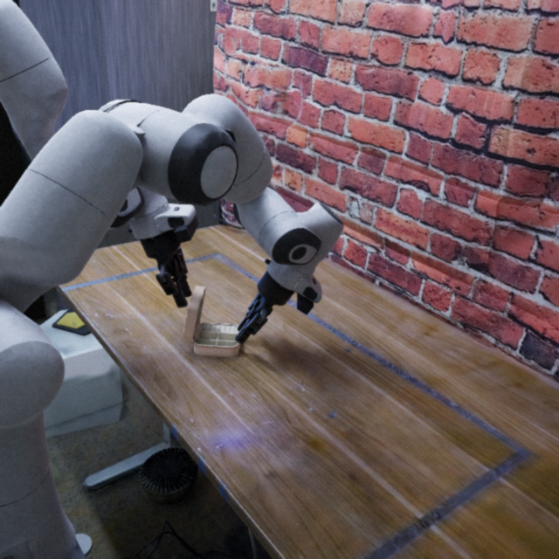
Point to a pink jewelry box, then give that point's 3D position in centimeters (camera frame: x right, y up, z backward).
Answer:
(206, 334), at (-16.5, -12.5, -129.6)

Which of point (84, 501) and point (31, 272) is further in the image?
point (84, 501)

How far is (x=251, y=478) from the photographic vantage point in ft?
3.072

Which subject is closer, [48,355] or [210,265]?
[48,355]

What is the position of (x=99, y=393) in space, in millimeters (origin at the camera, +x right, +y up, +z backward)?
(-742, -469, -2361)

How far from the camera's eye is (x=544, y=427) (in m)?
1.083

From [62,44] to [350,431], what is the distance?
2304mm

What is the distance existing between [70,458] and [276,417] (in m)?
1.378

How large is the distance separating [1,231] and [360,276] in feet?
3.834

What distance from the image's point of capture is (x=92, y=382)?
2320 mm

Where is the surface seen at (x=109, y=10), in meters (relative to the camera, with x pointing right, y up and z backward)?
(-0.778, 1.233, -2.627)

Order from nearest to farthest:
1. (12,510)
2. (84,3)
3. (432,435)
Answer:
(12,510) → (432,435) → (84,3)

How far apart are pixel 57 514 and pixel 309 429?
0.458m

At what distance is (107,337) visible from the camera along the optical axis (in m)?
1.298

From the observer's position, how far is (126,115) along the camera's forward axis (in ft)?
2.385

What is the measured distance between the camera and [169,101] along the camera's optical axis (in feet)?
9.679

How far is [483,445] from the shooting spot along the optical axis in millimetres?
1032

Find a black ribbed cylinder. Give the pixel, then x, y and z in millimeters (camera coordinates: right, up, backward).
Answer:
(162, 472), at (-406, -669, -1986)

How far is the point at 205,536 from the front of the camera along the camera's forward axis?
1.858m
